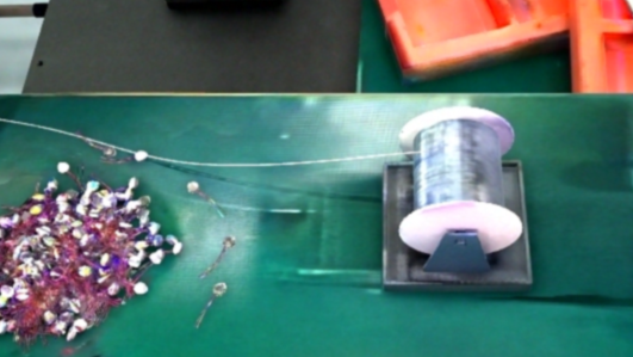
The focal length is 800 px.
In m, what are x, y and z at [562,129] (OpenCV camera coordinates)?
(0.171, -0.034, 0.555)

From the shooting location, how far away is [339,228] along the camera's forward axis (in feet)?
1.762

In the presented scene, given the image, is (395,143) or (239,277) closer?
(239,277)

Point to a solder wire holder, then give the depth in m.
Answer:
[467,211], 0.442 m

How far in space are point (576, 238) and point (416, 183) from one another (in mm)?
121

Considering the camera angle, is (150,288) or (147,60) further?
(147,60)

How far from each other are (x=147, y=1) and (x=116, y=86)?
0.497 ft

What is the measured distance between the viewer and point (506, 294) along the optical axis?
0.501m

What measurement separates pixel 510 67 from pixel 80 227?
62.0 cm

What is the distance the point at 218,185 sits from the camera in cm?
56.4

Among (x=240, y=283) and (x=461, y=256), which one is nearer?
(x=461, y=256)

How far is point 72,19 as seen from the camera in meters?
1.169

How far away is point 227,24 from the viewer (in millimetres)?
1130

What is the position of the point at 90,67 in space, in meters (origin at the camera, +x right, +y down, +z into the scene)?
(-0.315, -0.154, 1.121)

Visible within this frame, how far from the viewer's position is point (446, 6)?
3.398 ft

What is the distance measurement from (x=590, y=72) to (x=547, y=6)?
0.557ft

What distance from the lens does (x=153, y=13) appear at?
1156 mm

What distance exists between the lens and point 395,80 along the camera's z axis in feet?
3.266
